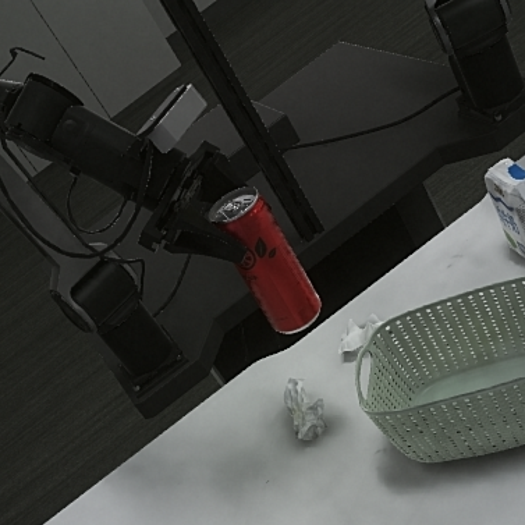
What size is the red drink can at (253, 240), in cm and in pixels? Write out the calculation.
Real size ≈ 15.3 cm
Edge pixels: (227, 193), (303, 329)
Size in the image = √((303 - 227)² + (329 - 193)²) = 156 px
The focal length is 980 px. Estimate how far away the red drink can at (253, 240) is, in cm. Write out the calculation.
Distance = focal length × real size / size in the image = 980 × 15.3 / 156 = 96.1 cm
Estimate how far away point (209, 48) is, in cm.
122.7
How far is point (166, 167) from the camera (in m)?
0.908
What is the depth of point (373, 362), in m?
1.008
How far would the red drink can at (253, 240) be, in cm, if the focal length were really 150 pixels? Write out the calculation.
Distance = focal length × real size / size in the image = 150 × 15.3 / 156 = 14.7 cm
